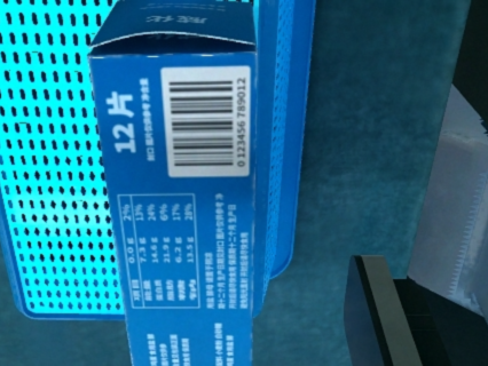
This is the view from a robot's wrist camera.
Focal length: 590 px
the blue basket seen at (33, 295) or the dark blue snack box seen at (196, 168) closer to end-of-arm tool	dark blue snack box
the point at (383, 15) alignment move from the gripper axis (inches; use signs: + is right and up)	[5.1, -1.3]
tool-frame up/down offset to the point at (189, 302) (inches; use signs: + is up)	-2.2
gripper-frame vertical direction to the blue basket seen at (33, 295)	down
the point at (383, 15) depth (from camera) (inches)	17.6
